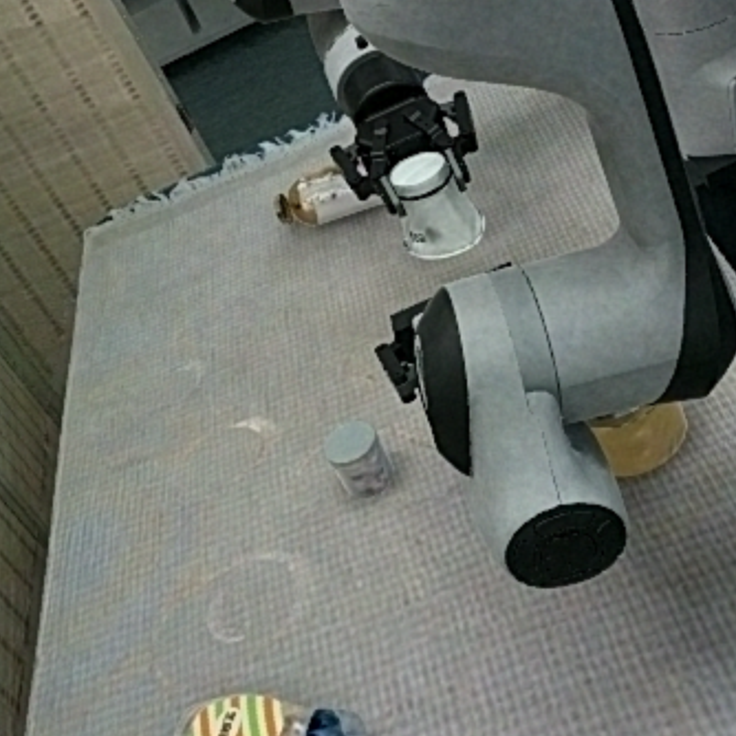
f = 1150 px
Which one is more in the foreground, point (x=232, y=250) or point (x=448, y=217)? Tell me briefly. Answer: Of point (x=232, y=250) and point (x=448, y=217), the camera is closer to point (x=448, y=217).
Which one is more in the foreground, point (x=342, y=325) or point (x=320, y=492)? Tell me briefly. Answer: Of point (x=342, y=325) and point (x=320, y=492), the camera is closer to point (x=320, y=492).
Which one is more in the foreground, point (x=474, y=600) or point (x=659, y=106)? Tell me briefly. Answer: Of point (x=474, y=600) and point (x=659, y=106), the camera is closer to point (x=659, y=106).
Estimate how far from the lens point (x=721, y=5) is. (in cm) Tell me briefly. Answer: Point (x=721, y=5) appears at a camera distance of 107.6cm.
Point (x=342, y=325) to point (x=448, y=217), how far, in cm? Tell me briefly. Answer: Point (x=342, y=325) and point (x=448, y=217) are 25.8cm apart.
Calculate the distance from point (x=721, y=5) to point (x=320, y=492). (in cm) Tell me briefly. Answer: Point (x=721, y=5) and point (x=320, y=492) sit about 59.2cm from each other.
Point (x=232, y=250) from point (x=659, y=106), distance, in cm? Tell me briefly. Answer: A straight line from point (x=232, y=250) to point (x=659, y=106) would be 92.6cm long.
